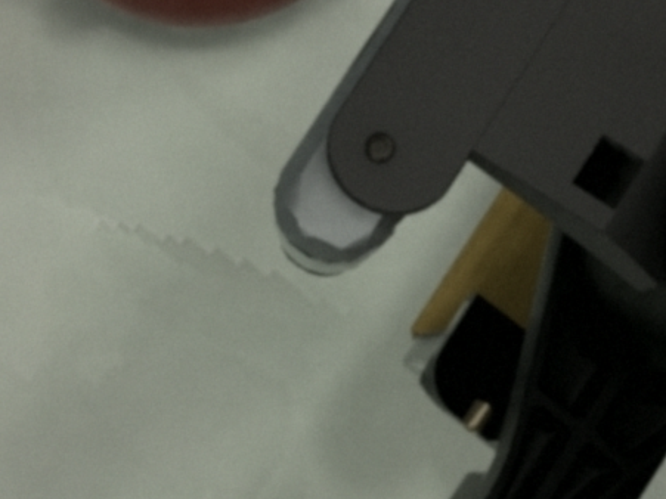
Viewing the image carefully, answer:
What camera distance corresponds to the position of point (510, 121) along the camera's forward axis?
45.44 inches

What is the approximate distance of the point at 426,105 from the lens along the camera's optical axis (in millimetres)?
1153

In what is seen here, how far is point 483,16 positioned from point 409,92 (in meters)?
0.02

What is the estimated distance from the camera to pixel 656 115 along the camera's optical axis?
45.55 inches

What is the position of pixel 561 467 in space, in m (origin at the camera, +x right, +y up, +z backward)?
(0.047, -0.044, -1.196)

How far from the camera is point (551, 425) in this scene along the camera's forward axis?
3.935 ft

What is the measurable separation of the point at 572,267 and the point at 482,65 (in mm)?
61

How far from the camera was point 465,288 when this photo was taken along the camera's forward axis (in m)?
1.28

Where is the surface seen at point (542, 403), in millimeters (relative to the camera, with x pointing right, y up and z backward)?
(43, -31, -1195)

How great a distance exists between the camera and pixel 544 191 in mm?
1152

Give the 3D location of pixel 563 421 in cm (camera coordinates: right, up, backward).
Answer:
(4.7, -3.5, -119.6)

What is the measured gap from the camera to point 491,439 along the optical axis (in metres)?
1.21

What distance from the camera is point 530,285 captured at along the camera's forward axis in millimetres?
1280

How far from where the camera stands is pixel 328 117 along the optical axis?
1156 mm
